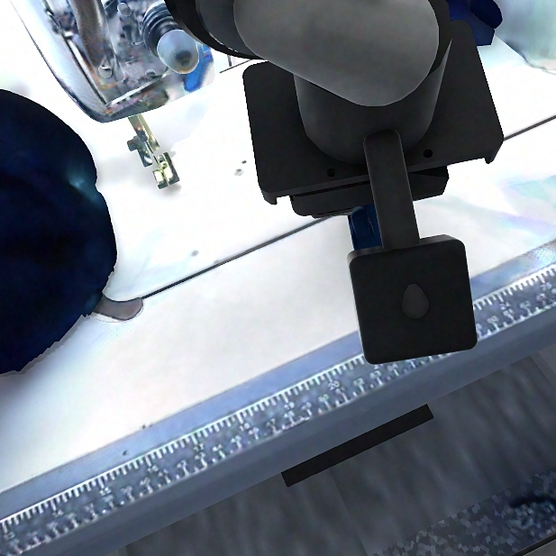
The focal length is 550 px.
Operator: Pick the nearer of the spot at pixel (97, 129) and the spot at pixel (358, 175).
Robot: The spot at pixel (358, 175)
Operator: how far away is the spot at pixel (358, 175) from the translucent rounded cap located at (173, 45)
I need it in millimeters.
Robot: 111 mm
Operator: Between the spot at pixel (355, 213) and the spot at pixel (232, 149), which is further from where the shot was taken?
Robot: The spot at pixel (232, 149)
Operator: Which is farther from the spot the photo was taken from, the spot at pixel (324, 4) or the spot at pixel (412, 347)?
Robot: The spot at pixel (412, 347)
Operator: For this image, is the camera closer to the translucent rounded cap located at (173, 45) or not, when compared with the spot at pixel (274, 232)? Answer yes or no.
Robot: Yes
